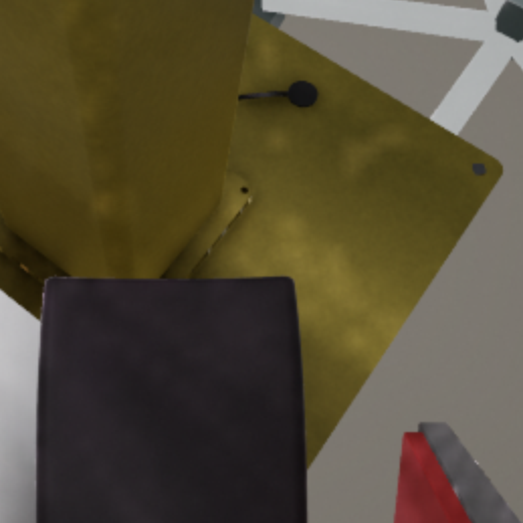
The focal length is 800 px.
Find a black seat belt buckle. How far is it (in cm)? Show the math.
Location: (170, 513)
Endpoints: (36, 447), (306, 447)
Apparent size = 306 − 36 = 270 px
True size ≈ 4.8 cm
Depth = focal length × true size ÷ apparent size = 800 × 4.8 ÷ 270 = 14.2 cm
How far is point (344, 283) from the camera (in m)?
0.670
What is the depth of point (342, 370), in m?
0.638
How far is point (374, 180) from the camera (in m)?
0.713
